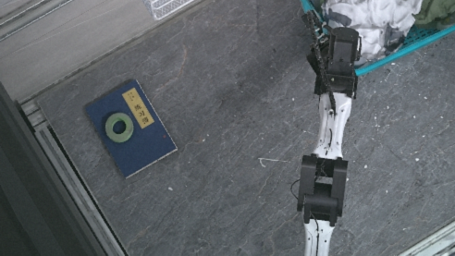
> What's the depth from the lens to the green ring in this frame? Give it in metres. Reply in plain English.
From the lens, the green ring is about 4.23 meters away.
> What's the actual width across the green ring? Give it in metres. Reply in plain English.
Width-wise, the green ring comes in at 0.06 meters.
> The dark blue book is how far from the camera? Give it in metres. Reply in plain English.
Looking through the camera, the dark blue book is about 4.23 meters away.
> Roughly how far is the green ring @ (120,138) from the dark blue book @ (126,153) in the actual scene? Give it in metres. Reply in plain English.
Taking depth into account, the green ring @ (120,138) and the dark blue book @ (126,153) are 0.04 meters apart.
